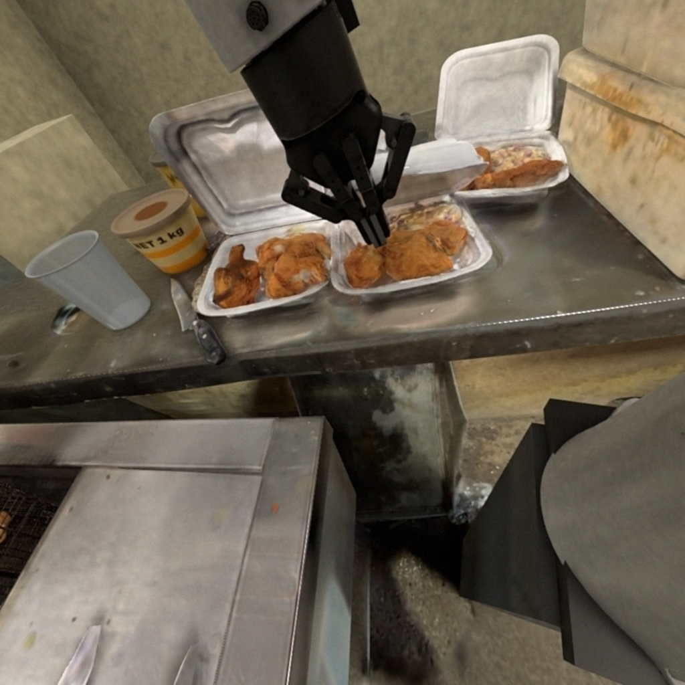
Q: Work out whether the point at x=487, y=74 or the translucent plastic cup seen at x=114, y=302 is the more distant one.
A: the point at x=487, y=74
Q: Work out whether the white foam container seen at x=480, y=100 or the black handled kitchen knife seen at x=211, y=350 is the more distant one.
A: the white foam container
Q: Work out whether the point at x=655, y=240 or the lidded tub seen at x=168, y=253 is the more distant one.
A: the lidded tub seen at x=168, y=253
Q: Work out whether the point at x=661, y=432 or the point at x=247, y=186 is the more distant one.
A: the point at x=247, y=186
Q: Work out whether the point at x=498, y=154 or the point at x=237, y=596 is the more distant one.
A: the point at x=498, y=154
